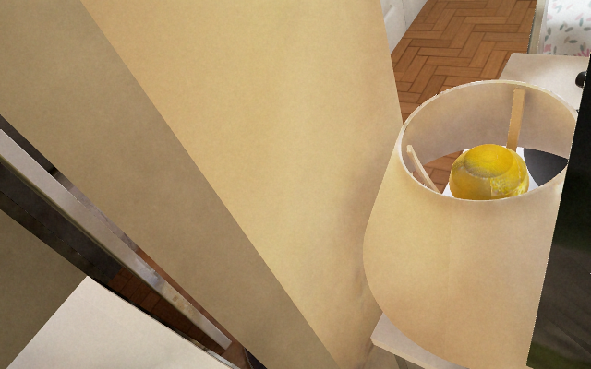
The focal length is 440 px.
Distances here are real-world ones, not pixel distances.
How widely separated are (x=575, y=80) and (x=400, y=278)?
1.247 ft

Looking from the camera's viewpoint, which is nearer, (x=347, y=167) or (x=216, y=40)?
(x=216, y=40)

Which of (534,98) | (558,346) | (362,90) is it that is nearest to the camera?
(558,346)

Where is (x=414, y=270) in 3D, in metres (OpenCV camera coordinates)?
(0.067, 0.049, 0.249)

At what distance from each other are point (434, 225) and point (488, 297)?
0.047m

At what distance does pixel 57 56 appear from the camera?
379mm

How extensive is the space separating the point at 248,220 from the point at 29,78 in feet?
0.818

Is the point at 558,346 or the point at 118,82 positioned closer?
the point at 558,346

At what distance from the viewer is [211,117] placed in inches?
8.36

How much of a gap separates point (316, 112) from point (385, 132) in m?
0.113

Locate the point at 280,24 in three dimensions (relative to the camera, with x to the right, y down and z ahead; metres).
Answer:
(-0.008, -0.086, 0.237)

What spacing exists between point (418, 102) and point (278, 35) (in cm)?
187.6

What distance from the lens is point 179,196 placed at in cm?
52.5

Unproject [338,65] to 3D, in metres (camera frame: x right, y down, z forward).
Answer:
(0.029, -0.079, 0.293)

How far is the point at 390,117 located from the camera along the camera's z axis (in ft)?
1.241

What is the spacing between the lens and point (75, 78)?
39.5 cm

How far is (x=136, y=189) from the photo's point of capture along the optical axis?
0.473 metres

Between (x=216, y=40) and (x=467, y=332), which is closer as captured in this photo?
(x=216, y=40)

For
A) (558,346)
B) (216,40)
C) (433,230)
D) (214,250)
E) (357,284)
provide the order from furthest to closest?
(214,250)
(357,284)
(433,230)
(216,40)
(558,346)

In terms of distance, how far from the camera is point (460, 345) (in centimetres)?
24.8

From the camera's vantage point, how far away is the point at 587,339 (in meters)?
0.154

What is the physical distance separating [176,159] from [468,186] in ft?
1.162

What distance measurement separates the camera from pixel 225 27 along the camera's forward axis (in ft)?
0.678
